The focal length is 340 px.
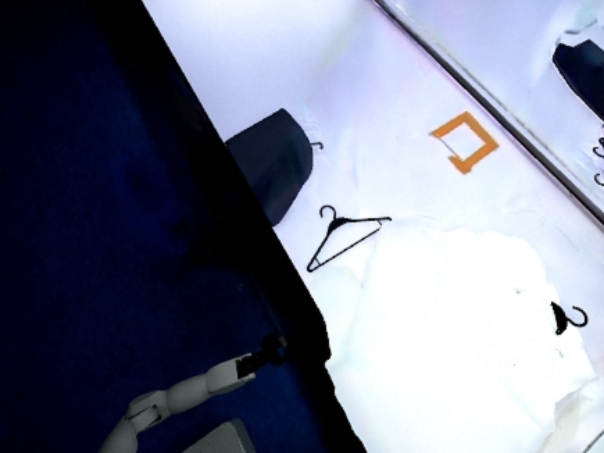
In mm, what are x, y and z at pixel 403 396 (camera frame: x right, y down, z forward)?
(358, 569, 1178)

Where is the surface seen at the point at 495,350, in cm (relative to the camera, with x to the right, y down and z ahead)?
(67.2, 42.2, 113.2)

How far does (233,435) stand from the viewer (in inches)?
72.52

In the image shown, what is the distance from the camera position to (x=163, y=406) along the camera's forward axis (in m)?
1.434

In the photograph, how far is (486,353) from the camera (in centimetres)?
114.0

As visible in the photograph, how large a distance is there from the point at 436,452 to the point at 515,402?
0.307 metres

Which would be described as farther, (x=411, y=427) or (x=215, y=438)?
(x=215, y=438)

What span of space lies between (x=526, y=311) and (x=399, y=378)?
20.38 inches

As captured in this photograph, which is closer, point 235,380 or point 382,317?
point 382,317

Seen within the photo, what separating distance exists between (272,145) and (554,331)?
138.4 cm

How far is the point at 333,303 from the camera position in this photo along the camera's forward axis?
4.502ft

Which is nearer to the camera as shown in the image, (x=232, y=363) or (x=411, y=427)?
(x=411, y=427)

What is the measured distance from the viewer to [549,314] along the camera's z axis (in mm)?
1157

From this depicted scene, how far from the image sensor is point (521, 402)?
42.91 inches

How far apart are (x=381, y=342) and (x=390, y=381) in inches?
4.96

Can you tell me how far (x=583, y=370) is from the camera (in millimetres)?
1106

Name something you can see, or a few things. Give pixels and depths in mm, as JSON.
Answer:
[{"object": "black hanger", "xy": [332, 228], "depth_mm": 1499}, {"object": "white cloth", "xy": [493, 254], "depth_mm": 1294}, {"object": "dark garment", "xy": [285, 166], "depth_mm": 1590}]

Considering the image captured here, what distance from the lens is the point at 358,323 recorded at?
4.300 feet
